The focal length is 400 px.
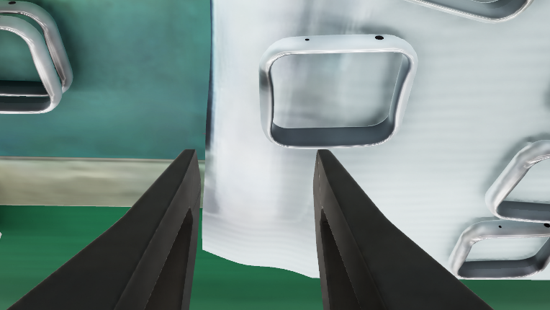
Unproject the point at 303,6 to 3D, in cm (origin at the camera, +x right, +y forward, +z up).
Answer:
(0.8, 11.4, 4.3)

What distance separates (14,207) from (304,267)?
0.182m

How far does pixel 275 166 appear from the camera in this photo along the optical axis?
16.2 cm

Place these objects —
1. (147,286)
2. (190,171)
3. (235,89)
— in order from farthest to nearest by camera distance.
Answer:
(235,89) → (190,171) → (147,286)

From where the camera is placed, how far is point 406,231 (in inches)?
7.33

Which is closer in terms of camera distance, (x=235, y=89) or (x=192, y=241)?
(x=192, y=241)

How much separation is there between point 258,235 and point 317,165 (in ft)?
0.346

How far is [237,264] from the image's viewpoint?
298 millimetres

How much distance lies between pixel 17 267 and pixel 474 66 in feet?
1.067

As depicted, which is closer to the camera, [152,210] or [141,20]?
[152,210]

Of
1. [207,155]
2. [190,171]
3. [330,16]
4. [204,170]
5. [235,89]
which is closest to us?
[190,171]

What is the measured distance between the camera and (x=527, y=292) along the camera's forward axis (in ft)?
1.115

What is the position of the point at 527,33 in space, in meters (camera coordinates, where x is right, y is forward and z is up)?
(0.073, 0.116, 0.035)

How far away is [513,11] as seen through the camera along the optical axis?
0.101m

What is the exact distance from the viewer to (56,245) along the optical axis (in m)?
0.273

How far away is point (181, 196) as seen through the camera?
0.083m

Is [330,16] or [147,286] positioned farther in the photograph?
[330,16]

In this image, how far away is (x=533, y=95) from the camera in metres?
0.132

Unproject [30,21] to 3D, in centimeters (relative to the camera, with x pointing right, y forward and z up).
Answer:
(-9.3, 14.5, 5.0)

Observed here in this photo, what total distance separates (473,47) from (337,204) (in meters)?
0.075

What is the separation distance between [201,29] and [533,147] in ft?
0.419

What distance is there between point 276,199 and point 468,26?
0.101 meters

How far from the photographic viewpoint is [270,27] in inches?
4.70
